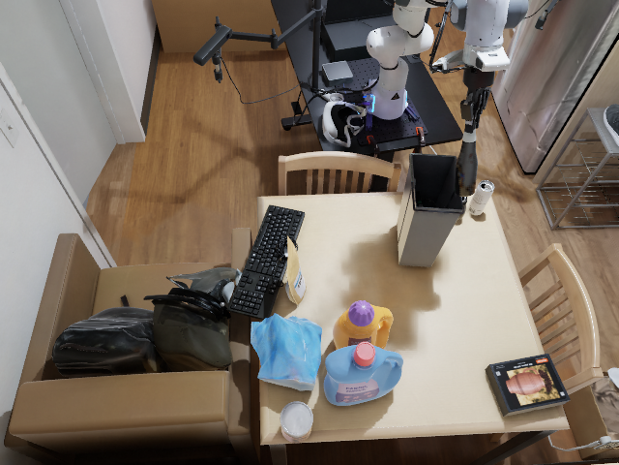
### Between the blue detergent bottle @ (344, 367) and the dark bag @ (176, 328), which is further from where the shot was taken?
dark bag

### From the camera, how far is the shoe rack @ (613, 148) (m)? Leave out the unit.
2.3

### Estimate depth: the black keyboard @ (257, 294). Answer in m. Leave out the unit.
1.7

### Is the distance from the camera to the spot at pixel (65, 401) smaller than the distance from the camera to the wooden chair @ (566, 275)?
yes

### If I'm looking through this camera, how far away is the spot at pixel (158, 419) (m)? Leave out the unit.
1.4

